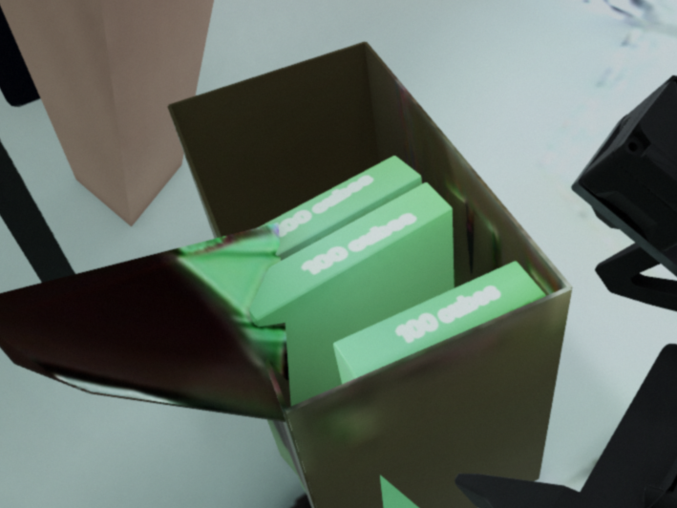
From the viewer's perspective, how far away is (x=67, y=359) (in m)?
0.494

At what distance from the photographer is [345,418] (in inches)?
22.69

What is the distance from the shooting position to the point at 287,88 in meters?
0.887

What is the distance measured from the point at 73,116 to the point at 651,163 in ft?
3.680

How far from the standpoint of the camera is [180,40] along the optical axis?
1.087 meters

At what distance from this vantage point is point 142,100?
105.4 centimetres

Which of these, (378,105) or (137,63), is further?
(137,63)

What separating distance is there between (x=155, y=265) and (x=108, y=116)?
0.532 m

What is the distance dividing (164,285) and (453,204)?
1.133 feet

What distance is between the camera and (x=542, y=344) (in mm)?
623

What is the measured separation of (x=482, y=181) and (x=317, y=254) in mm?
181

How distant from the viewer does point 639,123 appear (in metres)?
0.142

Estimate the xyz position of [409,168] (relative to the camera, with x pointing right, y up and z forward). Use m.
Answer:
(0.067, 0.081, 0.688)

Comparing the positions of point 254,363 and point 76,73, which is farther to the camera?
point 76,73

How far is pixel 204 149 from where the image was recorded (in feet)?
2.950

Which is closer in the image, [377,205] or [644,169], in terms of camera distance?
[644,169]

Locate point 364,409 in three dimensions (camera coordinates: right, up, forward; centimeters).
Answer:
(2.1, -12.2, 57.8)
